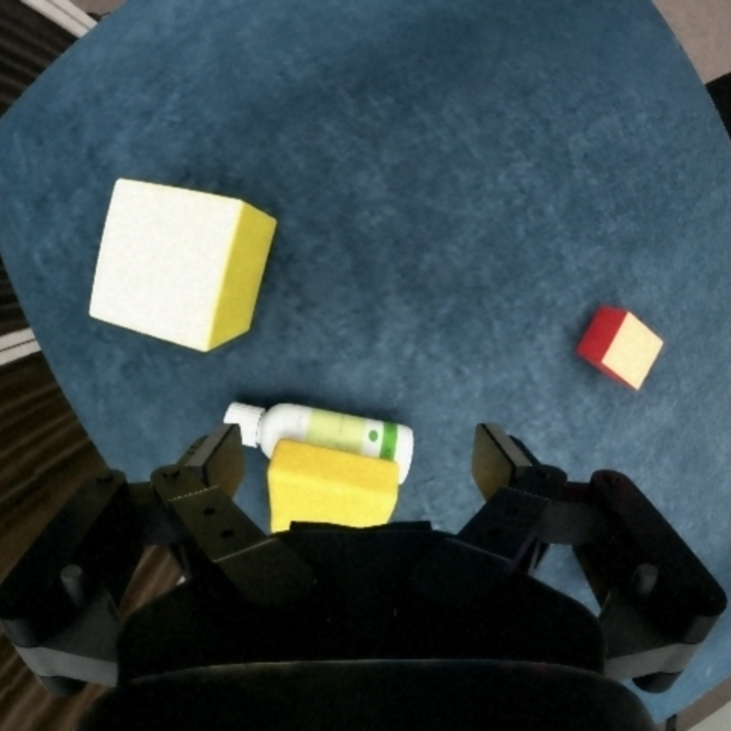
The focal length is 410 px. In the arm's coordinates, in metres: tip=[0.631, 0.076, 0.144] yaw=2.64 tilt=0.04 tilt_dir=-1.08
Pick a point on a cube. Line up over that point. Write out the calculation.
Cube: at (620, 360)
Going straight down, the gripper lands at: (362, 372)
Gap right in the image ≈ 0.158 m
Gap up in the image ≈ 0.017 m
Image right, in the arm's axes = (cos(yaw), sin(yaw)) = (cos(2.64), sin(2.64)) = (-0.877, 0.481)
Image up, in the arm's axes = (-sin(yaw), cos(yaw)) = (-0.481, -0.877)
Move = gap right × image right + gap up × image up = 0.158 × (-0.877, 0.481) + 0.017 × (-0.481, -0.877) = (-0.147, 0.061) m
Goal = tip + move = (0.631, 0.076) + (-0.147, 0.061) = (0.484, 0.137) m
Length of the move = √((-0.147)² + 0.061²) = 0.159 m
Lined up before the move (within 0.02 m)? 0.159 ≥ 0.02, so no
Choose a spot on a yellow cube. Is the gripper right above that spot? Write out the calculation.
Yellow cube: at (168, 274)
Going straight down, the gripper lands at: (362, 372)
Gap right in the image ≈ -0.090 m
Gap up in the image ≈ 0.064 m
Image right, in the arm's axes = (cos(yaw), sin(yaw)) = (cos(2.64), sin(2.64)) = (-0.877, 0.481)
Image up, in the arm's axes = (-sin(yaw), cos(yaw)) = (-0.481, -0.877)
Move = gap right × image right + gap up × image up = -0.090 × (-0.877, 0.481) + 0.064 × (-0.481, -0.877) = (0.048, -0.099) m
Goal = tip + move = (0.631, 0.076) + (0.048, -0.099) = (0.679, -0.023) m
Length of the move = √(0.048² + (-0.099)²) = 0.110 m
Lined up (within 0.02 m)? 0.110 ≥ 0.02, so no
